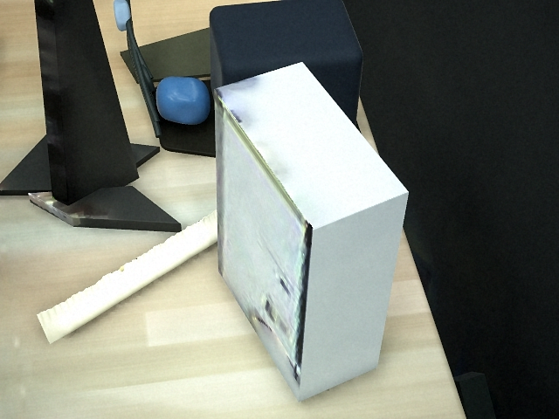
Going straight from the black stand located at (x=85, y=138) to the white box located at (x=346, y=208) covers 239mm.
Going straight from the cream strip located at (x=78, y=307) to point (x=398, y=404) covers 207mm.
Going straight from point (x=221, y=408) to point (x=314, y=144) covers 179mm.
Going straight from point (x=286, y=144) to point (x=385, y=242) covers 73mm.
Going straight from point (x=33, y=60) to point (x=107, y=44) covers 61mm.
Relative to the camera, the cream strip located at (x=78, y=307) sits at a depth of 642mm.
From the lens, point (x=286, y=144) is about 534mm away.
